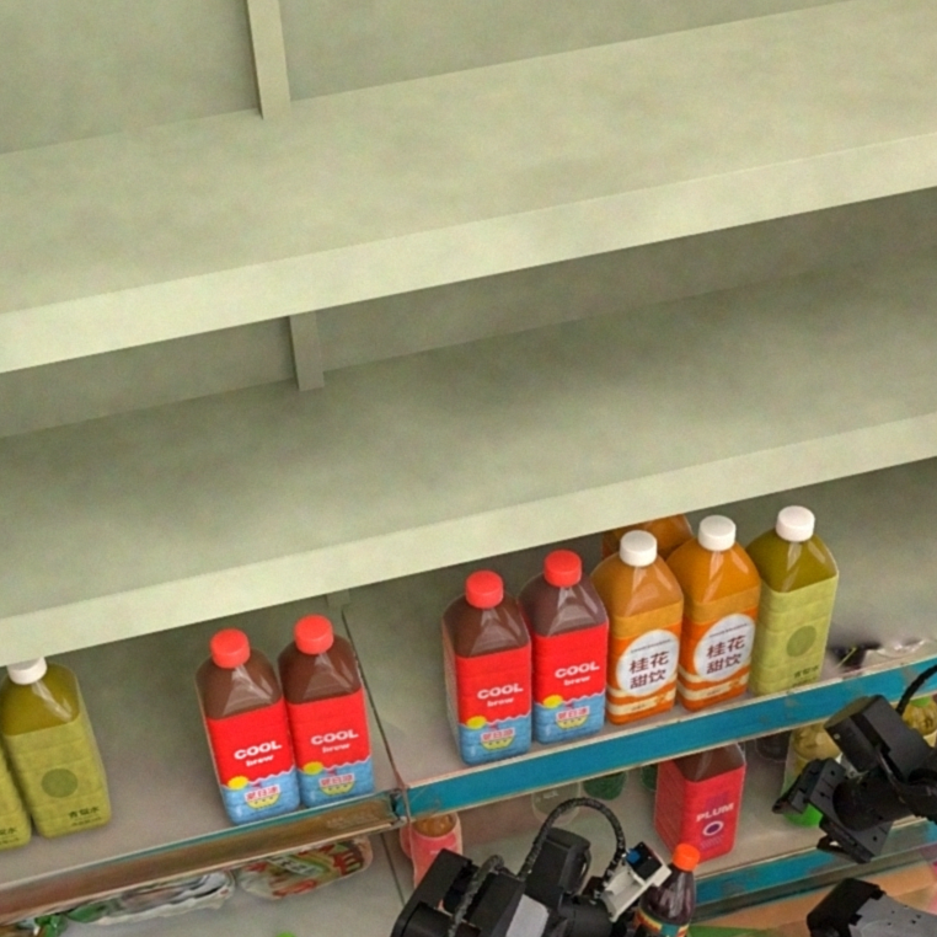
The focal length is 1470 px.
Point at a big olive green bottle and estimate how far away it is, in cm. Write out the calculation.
Position in the image: (786, 644)
Edges: (757, 611), (832, 610)
Size in the image = sqrt((832 - 757)**2 + (611 - 610)**2) = 75 px
True size ~ 8.5 cm
Distance = focal length * true size / size in the image = 1470 * 8.5 / 75 = 166.6 cm
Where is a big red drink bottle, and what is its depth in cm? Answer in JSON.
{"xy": [326, 703], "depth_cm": 154.8}
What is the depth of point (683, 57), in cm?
149.1
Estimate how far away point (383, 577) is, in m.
1.491
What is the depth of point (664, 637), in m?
1.640
